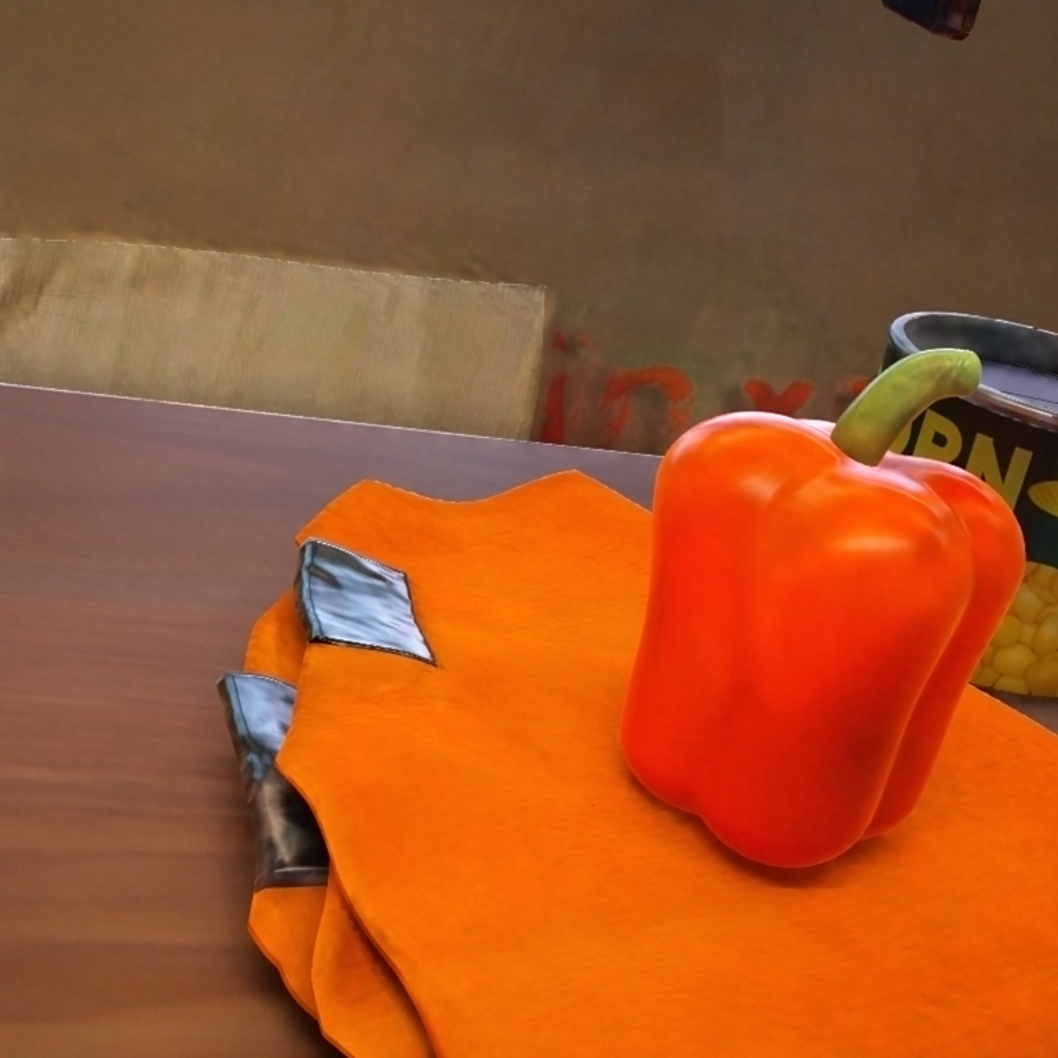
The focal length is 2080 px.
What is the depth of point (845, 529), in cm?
25.8
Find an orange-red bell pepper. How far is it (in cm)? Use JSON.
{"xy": [839, 671], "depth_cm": 26.1}
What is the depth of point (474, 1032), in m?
0.231
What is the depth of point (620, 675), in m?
0.322
